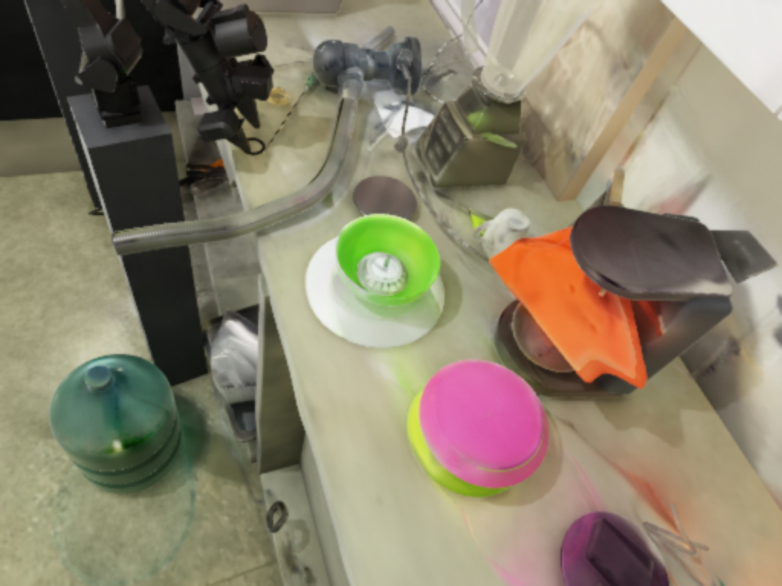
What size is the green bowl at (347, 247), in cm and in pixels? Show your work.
Physical size ~ 15.7 cm
Edges: (336, 260), (439, 260)
Apparent size = 439 - 336 = 103 px
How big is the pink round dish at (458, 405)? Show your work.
Physical size ~ 17.6 cm
Edges: (433, 374), (532, 472)
Apparent size = sqrt((532 - 433)**2 + (472 - 374)**2) = 139 px
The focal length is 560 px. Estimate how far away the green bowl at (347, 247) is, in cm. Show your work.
Depth = focal length * physical size / apparent size = 560 * 15.7 / 103 = 85.4 cm
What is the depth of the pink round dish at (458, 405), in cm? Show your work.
Depth = focal length * physical size / apparent size = 560 * 17.6 / 139 = 70.9 cm
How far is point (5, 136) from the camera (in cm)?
217.1
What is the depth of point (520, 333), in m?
0.817
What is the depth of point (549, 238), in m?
0.844
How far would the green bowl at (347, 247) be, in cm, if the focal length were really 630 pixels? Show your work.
Depth = focal length * physical size / apparent size = 630 * 15.7 / 103 = 96.0 cm
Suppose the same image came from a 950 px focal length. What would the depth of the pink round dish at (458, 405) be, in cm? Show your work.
Depth = focal length * physical size / apparent size = 950 * 17.6 / 139 = 120.3 cm
